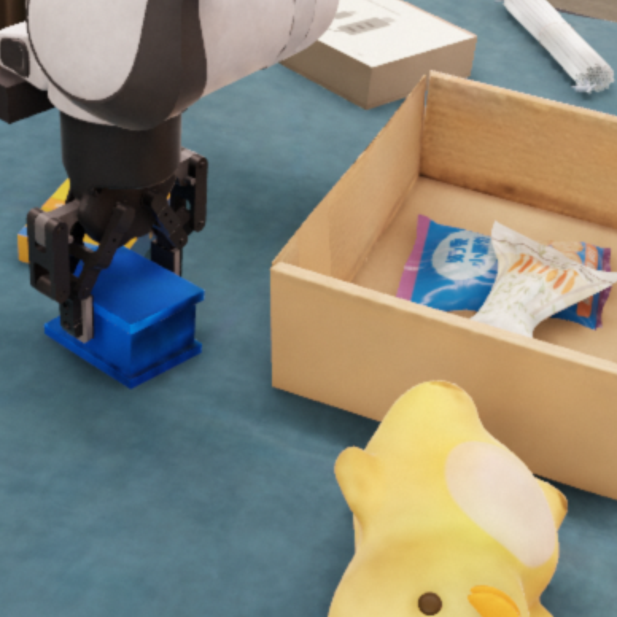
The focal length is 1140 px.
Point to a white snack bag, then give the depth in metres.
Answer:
(538, 296), 0.848 metres

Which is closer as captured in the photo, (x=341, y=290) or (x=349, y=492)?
(x=349, y=492)

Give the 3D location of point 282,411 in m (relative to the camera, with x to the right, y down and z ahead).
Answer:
(-0.018, 0.070, 0.783)

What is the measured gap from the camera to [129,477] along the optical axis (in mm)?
719

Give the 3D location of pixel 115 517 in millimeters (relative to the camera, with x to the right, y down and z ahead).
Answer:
(-115, 125, 691)

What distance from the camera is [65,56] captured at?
533 mm

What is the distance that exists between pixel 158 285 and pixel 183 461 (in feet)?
0.427

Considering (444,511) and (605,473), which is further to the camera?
(605,473)

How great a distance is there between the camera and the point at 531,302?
0.844 m

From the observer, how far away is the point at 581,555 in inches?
27.42

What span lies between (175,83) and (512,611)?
286mm

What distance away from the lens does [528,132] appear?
101.1 cm

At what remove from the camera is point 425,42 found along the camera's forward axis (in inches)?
48.01

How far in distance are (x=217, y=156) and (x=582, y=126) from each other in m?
0.337

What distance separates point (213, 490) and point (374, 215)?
317mm

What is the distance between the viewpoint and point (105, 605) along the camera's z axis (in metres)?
0.638

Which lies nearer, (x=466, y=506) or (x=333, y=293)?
(x=466, y=506)

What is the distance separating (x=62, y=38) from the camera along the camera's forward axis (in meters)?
0.529
